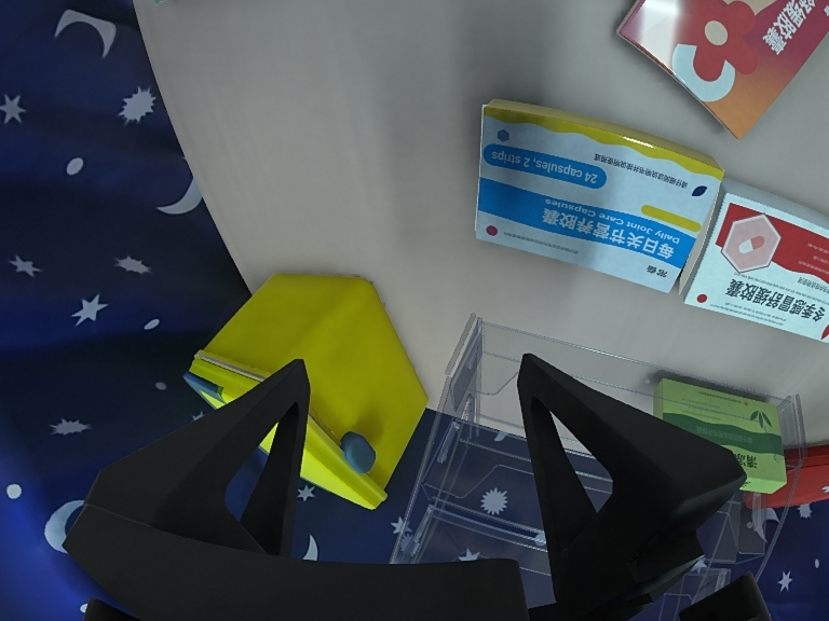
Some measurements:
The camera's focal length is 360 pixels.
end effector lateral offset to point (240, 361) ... 14.1 cm to the left
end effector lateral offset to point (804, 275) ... 21.7 cm to the right
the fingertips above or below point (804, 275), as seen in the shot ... below
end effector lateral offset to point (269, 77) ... 9.8 cm to the left
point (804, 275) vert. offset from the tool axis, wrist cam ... 3.6 cm up
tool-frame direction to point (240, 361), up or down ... down
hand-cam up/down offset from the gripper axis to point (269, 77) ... 11.4 cm up
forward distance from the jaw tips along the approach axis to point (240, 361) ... 12.4 cm
